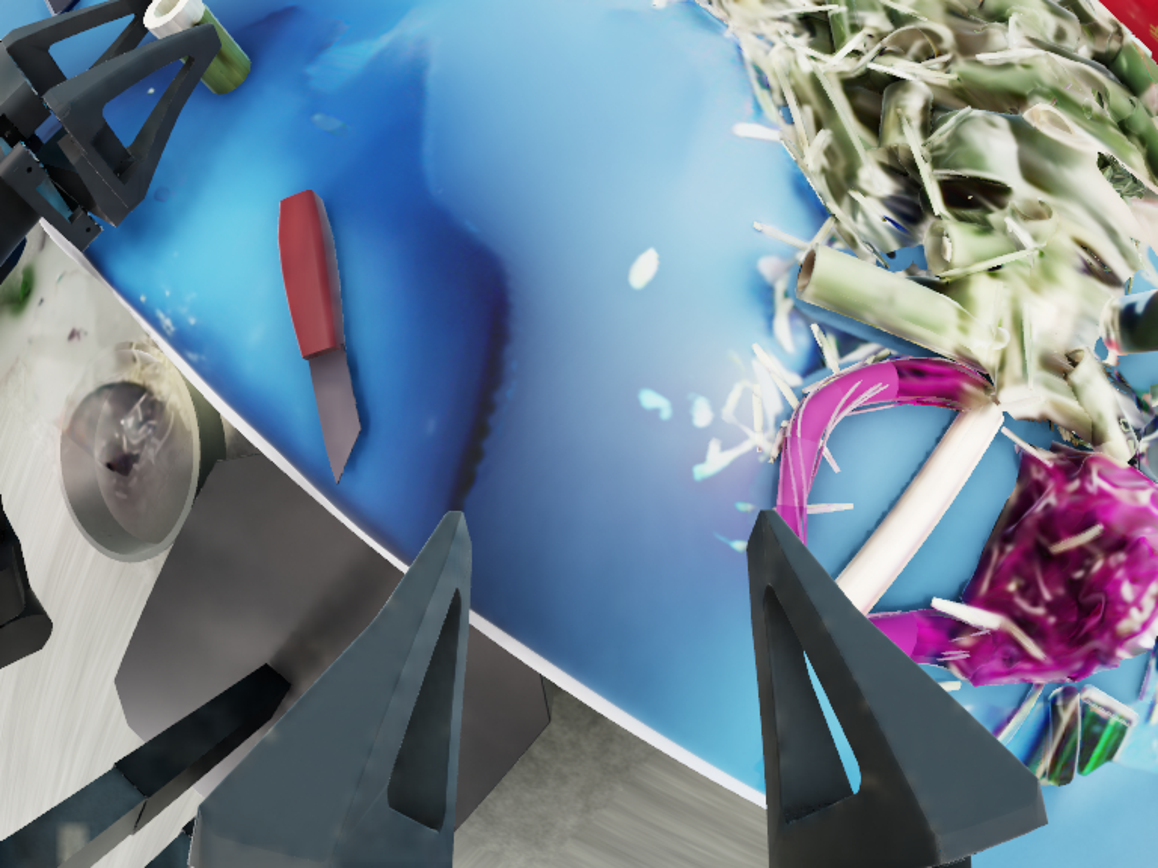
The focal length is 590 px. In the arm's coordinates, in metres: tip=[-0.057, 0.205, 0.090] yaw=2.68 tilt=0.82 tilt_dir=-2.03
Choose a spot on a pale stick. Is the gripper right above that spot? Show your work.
Pale stick: pixel (962, 454)
Where the gripper would land: (596, 494)
Offset right in the picture: about 0.151 m
Offset up in the picture: about 0.014 m
Picture right, in the arm's axes = (cos(yaw), sin(yaw)) = (cos(2.68), sin(2.68)) = (-0.895, 0.445)
Picture up, in the arm's axes = (-sin(yaw), cos(yaw)) = (-0.445, -0.895)
Move = offset right * picture right + offset up * picture up = 0.151 * (-0.895, 0.445) + 0.014 * (-0.445, -0.895) = (-0.141, 0.055) m
Target = tip + move = (-0.057, 0.205) + (-0.141, 0.055) = (-0.198, 0.260) m
Length of the move = sqrt((-0.141)^2 + 0.055^2) = 0.151 m
Lined up (within 0.02 m)? 0.151 >= 0.02, so no
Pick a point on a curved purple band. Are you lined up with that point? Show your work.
Curved purple band: pixel (925, 385)
Where the gripper would land: (596, 494)
Offset right in the picture: about 0.131 m
Offset up in the picture: about 0.042 m
Picture right, in the arm's axes = (cos(yaw), sin(yaw)) = (cos(2.68), sin(2.68)) = (-0.895, 0.445)
Picture up, in the arm's axes = (-sin(yaw), cos(yaw)) = (-0.445, -0.895)
Move = offset right * picture right + offset up * picture up = 0.131 * (-0.895, 0.445) + 0.042 * (-0.445, -0.895) = (-0.136, 0.021) m
Target = tip + move = (-0.057, 0.205) + (-0.136, 0.021) = (-0.193, 0.226) m
Length of the move = sqrt((-0.136)^2 + 0.021^2) = 0.138 m
Lined up (within 0.02 m)? 0.138 >= 0.02, so no
